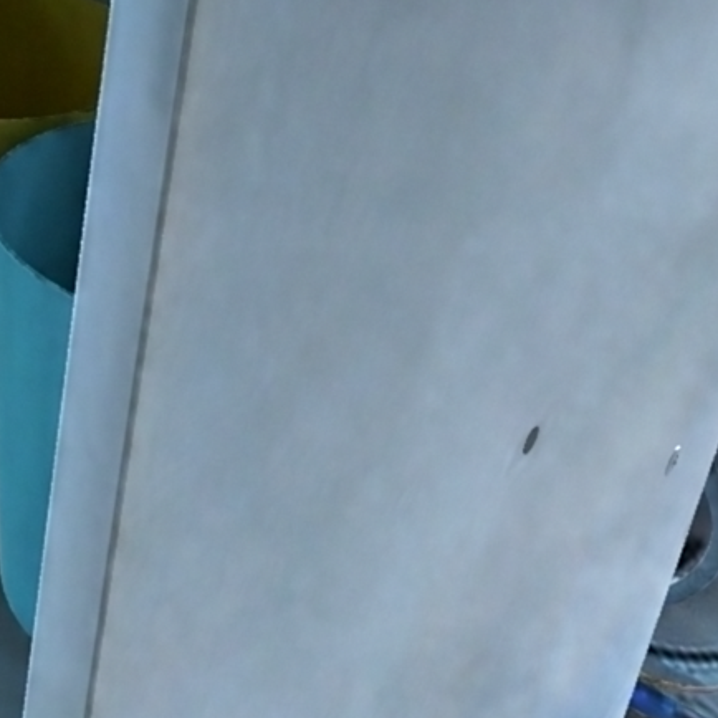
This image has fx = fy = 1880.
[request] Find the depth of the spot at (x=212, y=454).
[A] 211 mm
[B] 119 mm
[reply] A
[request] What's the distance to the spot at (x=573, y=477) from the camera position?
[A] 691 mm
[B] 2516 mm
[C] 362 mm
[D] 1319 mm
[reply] C
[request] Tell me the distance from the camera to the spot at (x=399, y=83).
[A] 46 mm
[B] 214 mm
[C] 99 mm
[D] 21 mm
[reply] B
